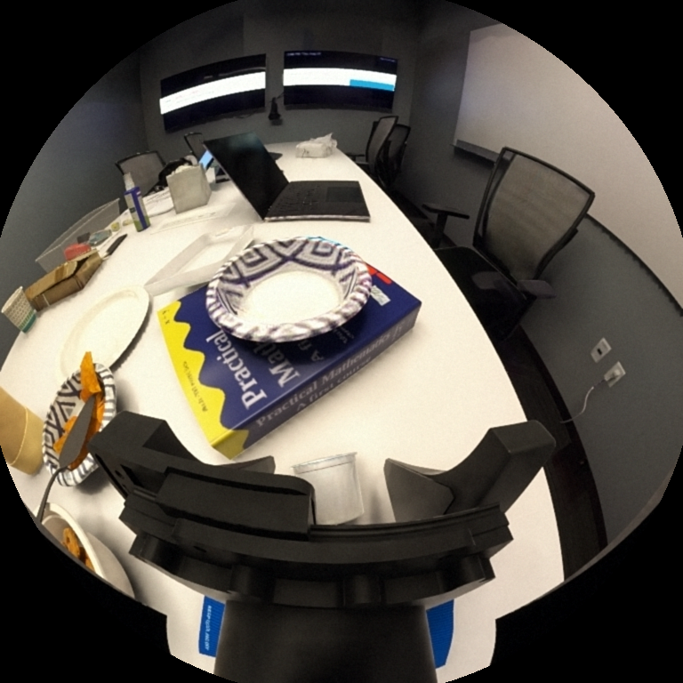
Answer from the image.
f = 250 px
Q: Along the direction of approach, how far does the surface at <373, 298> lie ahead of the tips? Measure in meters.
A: 0.139 m
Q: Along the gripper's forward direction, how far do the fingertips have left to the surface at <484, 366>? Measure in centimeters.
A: 11.1 cm
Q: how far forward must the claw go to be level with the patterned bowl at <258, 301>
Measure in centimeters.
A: 12.6 cm
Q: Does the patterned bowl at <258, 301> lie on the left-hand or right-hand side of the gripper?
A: left
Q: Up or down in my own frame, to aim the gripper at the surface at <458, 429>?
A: down
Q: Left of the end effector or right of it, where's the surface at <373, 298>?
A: right
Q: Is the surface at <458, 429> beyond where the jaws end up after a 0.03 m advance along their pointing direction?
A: yes
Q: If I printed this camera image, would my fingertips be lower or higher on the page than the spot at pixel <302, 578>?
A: higher
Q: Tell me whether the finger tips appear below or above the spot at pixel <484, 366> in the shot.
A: below
